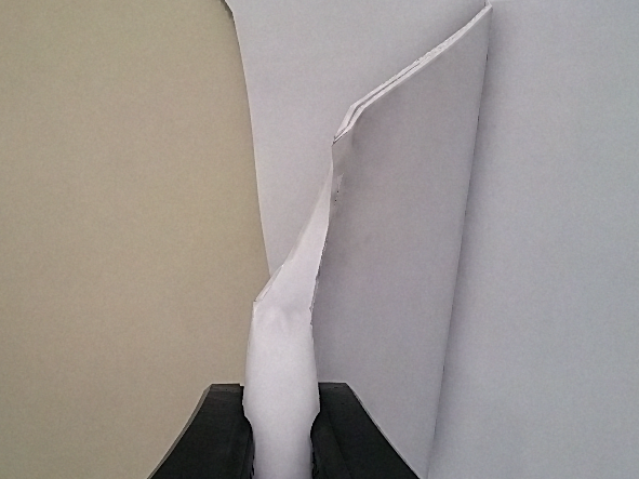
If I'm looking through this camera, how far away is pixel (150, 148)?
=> 20.2 cm or so.
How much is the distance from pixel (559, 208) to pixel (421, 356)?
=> Around 3.9 cm.
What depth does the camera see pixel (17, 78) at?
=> Close to 20.4 cm.
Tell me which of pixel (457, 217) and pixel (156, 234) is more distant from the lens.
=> Pixel (156, 234) is further.
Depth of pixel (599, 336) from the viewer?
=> I'd estimate 18.3 cm.
